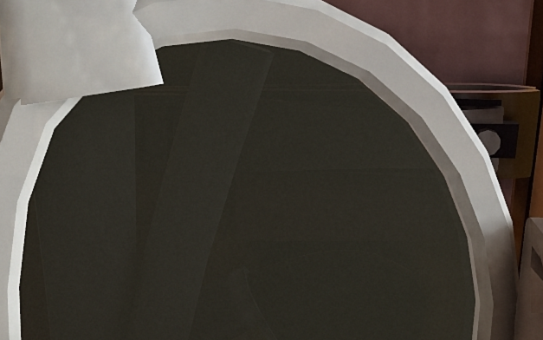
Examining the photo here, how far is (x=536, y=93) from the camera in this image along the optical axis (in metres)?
0.112

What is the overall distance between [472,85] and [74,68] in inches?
2.84

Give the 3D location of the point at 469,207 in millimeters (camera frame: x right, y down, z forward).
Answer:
(14, 3, 65)

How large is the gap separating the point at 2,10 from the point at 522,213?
0.097 m

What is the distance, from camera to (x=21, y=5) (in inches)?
2.07

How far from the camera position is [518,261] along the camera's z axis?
0.135 metres

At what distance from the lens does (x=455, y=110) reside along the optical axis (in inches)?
2.50

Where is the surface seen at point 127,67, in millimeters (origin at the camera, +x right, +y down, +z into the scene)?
(-9, -6, 55)

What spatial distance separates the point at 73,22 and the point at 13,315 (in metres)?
0.018

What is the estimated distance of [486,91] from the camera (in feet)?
0.366

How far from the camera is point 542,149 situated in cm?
12.7

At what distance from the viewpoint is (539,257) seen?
0.207 ft

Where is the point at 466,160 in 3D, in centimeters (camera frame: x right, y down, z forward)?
(1.4, -0.1, 6.4)

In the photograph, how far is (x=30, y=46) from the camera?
0.173ft

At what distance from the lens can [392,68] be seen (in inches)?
2.41
